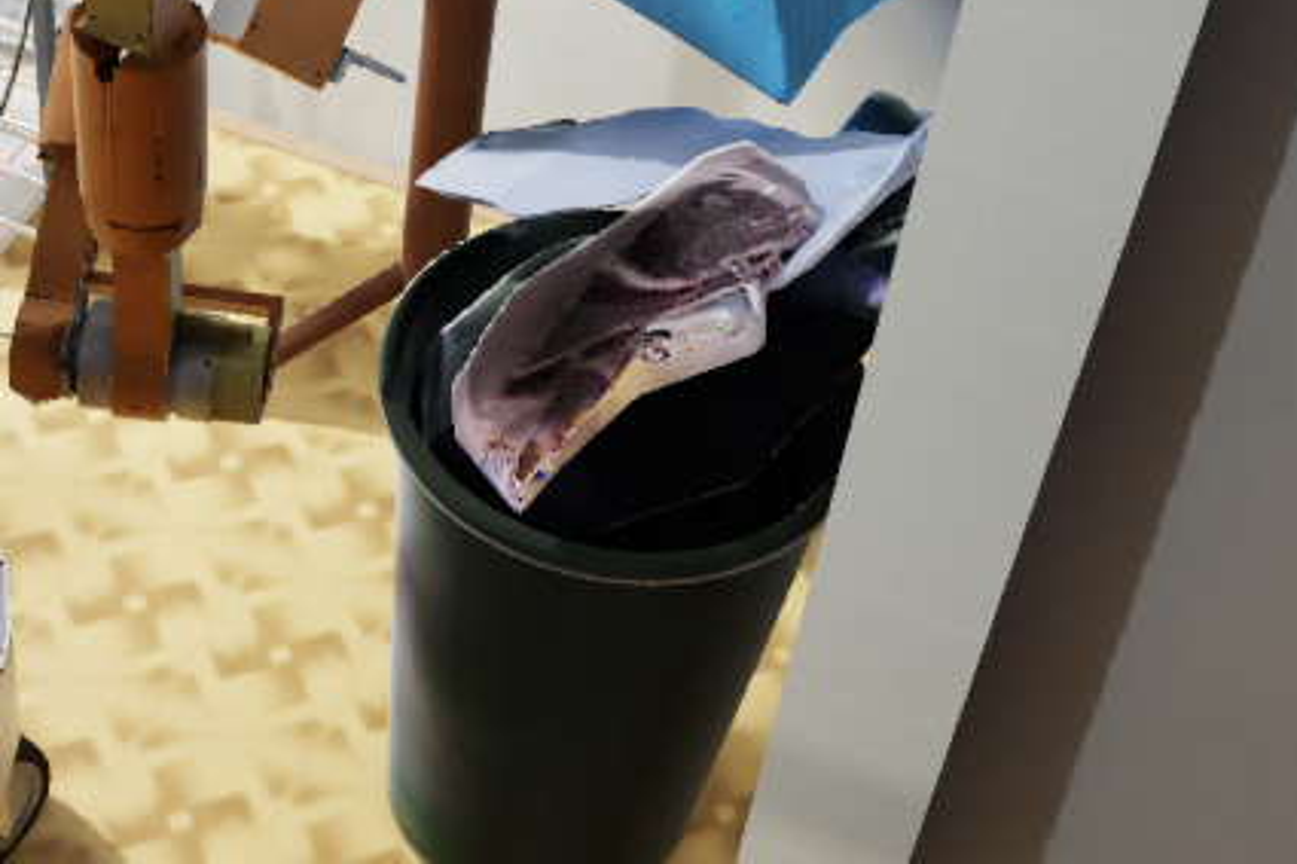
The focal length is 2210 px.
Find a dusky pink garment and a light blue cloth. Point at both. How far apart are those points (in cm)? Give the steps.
Dusky pink garment: pixel (663, 288), depth ≈ 157.0 cm
Light blue cloth: pixel (477, 175), depth ≈ 175.2 cm
Gap in the image plane ≈ 18.1 cm
Depth gap = 175.2 − 157.0 = 18.2 cm
Straight-line distance = √(gap in the image plane² + depth gap²) = √(18.1² + 18.2²) = 25.7 cm
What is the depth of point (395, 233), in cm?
264.8
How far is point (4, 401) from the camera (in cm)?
234.8
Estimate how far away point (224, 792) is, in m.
2.05
